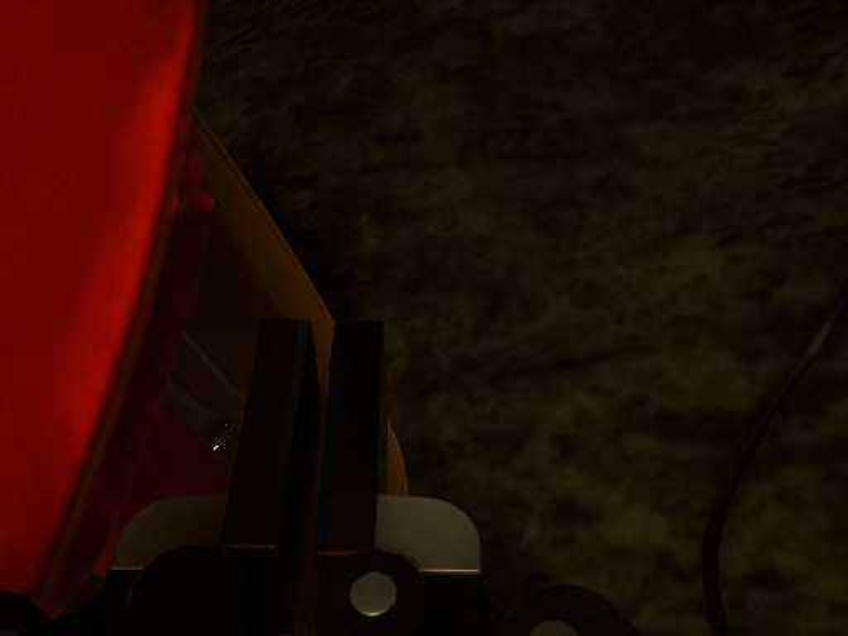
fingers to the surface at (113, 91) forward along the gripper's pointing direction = 4.6 centimeters
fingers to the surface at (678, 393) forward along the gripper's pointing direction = 14.8 centimeters
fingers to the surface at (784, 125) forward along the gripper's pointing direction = 27.2 centimeters
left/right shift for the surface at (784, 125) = Right by 17.7 centimeters
